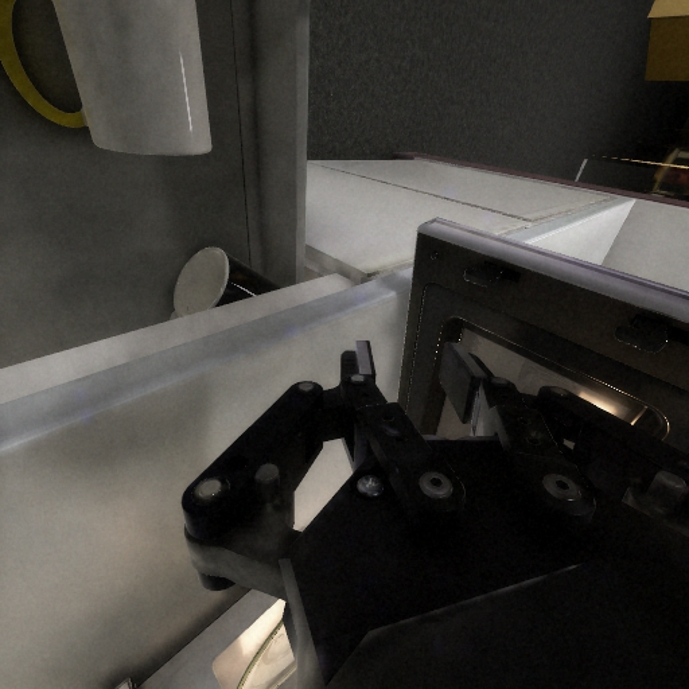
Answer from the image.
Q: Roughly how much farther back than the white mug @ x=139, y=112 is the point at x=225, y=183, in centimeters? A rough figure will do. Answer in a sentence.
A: The point at x=225, y=183 is 13 centimeters farther back.
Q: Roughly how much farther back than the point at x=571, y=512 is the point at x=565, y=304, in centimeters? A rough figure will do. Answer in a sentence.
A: The point at x=565, y=304 is 15 centimeters farther back.
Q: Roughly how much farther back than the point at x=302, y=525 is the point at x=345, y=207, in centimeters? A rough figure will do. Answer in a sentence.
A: The point at x=345, y=207 is 18 centimeters farther back.
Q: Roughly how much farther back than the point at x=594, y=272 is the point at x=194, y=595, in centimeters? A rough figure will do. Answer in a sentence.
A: The point at x=194, y=595 is 11 centimeters farther back.
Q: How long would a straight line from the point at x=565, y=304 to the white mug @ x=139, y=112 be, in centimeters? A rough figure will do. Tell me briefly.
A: Somewhere around 30 centimeters.
